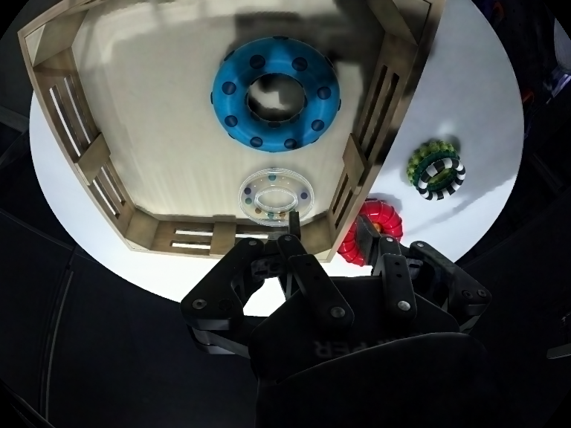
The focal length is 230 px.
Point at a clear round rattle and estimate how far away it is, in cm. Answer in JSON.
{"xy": [291, 180], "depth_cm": 22.2}
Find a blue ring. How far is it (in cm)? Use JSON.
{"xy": [271, 57], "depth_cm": 12.2}
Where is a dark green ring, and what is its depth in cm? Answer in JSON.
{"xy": [418, 171], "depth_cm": 21.0}
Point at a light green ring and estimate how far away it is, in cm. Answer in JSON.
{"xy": [443, 147], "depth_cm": 19.3}
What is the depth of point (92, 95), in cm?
14.4
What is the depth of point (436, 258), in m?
0.103
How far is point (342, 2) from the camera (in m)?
0.108
